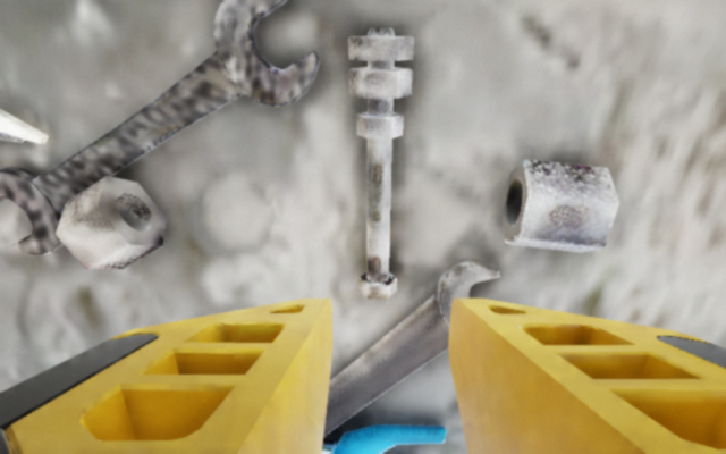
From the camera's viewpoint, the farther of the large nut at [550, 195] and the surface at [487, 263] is the surface at [487, 263].
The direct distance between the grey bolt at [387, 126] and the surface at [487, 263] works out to 50 mm.
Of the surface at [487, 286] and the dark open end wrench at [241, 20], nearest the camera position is the dark open end wrench at [241, 20].
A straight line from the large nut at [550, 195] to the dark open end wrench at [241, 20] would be 82 mm long.
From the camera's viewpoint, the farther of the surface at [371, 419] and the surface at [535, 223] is the surface at [371, 419].
